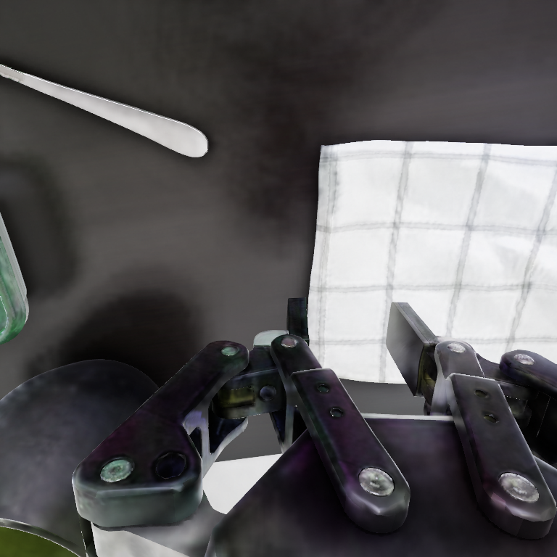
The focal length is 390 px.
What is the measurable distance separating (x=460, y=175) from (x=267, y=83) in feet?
0.345

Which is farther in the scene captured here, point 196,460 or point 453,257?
point 453,257

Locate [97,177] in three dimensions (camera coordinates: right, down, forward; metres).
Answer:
(-0.092, -0.052, 0.198)

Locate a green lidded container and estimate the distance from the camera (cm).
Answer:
[16,272], 19.2 cm

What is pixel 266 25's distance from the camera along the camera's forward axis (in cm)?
17.2

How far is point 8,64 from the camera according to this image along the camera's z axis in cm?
17.7

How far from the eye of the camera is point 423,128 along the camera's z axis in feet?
0.623

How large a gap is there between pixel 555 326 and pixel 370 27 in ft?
0.640

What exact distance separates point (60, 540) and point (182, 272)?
0.129 m

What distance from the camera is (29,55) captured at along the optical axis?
175mm

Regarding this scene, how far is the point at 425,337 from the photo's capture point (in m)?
0.134

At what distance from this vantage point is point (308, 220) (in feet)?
0.684

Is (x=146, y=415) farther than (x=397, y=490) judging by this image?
Yes

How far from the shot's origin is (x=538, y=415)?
12.1cm

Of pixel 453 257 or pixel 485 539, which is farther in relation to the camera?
pixel 453 257

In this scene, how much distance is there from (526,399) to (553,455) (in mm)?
16

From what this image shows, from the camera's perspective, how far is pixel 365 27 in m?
0.173

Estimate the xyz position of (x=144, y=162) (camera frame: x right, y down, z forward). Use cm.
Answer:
(-6.7, -5.8, 19.5)
